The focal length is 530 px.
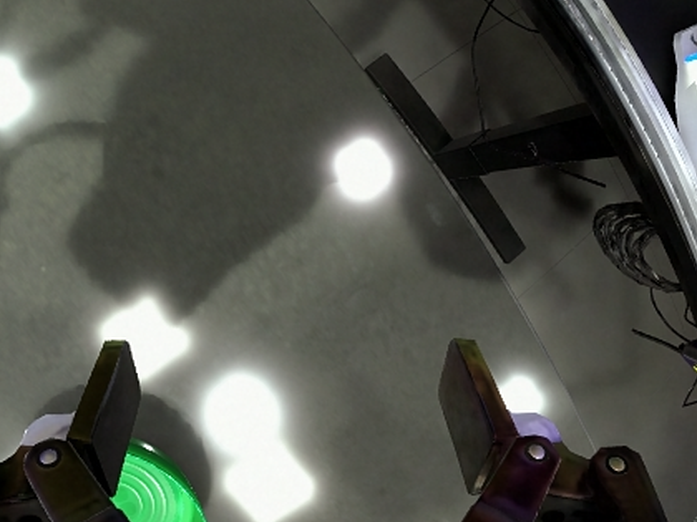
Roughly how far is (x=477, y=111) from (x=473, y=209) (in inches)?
10.76

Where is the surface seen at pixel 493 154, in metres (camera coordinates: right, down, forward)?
(0.263, -0.189, 0.913)

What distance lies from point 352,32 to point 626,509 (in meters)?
1.26

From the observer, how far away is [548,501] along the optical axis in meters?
0.10

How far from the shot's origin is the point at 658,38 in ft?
1.37

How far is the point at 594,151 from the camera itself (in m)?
0.65

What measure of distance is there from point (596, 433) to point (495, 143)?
1.06 m

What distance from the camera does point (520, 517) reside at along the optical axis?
0.09 m

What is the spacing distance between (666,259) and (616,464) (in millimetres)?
1649

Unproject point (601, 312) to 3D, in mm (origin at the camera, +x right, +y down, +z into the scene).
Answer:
(737, 142, 1409)

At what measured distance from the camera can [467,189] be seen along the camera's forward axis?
1.18m

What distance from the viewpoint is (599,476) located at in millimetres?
96

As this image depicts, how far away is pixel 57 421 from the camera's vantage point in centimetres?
10.2

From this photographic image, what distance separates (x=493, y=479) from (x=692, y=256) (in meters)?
0.47

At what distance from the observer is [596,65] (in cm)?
40.4

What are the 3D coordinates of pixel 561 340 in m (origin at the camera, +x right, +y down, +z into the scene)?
(0.600, 0.216, 1.386)

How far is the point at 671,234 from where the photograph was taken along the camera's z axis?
454 millimetres

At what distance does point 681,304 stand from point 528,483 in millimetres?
1744
